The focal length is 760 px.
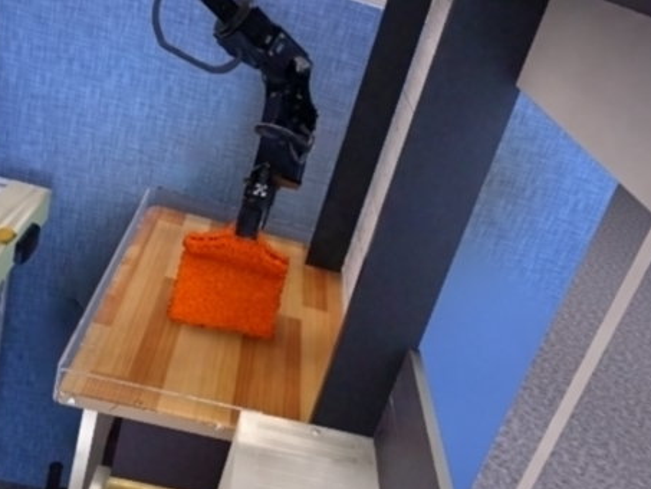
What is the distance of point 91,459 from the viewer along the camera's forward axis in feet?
2.195

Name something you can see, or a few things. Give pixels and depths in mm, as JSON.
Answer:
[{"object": "orange cloth", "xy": [230, 269], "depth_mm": 742}]

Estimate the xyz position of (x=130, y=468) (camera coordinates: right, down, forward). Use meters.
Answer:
(-0.164, 0.187, 0.635)

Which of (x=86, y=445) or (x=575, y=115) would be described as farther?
(x=86, y=445)

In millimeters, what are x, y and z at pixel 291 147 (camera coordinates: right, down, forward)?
(-33, -92, 720)

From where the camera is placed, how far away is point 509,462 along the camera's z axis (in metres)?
1.598

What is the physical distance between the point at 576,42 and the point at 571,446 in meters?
1.482

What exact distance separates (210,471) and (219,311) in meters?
0.160

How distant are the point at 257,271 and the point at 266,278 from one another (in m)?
0.012

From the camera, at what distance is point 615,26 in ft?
1.234

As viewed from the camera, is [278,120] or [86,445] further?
[278,120]

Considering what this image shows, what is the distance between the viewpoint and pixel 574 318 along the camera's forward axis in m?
2.378

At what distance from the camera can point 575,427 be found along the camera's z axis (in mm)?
1798

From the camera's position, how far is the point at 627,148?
333 mm

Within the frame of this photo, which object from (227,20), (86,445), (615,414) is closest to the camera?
(86,445)

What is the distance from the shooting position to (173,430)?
0.619 meters

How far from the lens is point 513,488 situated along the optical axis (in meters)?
1.524

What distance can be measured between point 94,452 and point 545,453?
469 mm
